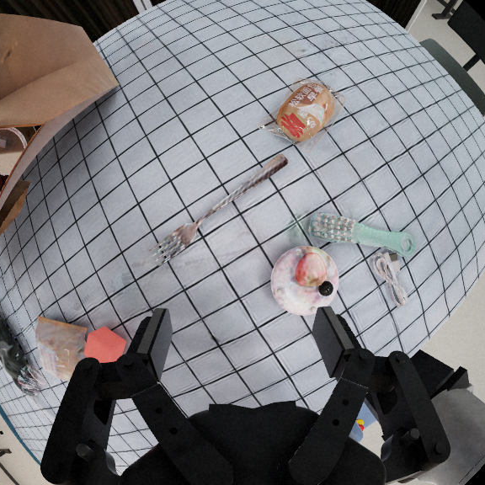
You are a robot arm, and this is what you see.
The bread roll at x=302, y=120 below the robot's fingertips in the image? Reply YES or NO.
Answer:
NO.
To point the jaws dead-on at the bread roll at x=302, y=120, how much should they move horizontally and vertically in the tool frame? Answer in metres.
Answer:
Right: 0.066 m, up: 0.129 m.
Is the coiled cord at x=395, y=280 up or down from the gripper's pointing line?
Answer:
Down.
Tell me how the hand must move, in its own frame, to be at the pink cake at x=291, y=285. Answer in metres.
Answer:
Right: 0.047 m, down: 0.020 m, forward: 0.065 m.
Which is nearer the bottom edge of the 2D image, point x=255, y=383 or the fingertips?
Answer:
Point x=255, y=383.
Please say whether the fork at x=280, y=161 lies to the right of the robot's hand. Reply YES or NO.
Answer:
YES.
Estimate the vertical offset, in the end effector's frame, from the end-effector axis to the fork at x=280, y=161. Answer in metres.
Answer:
Up: 0.085 m.
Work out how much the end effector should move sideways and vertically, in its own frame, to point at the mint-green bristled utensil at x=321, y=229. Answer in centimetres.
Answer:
Right: 8.6 cm, up: 1.9 cm.
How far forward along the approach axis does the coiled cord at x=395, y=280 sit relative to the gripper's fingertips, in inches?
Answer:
3.0 in.
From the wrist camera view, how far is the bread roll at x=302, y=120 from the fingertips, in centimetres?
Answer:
19.3 cm.
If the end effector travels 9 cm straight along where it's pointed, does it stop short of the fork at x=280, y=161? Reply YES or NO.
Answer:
YES.
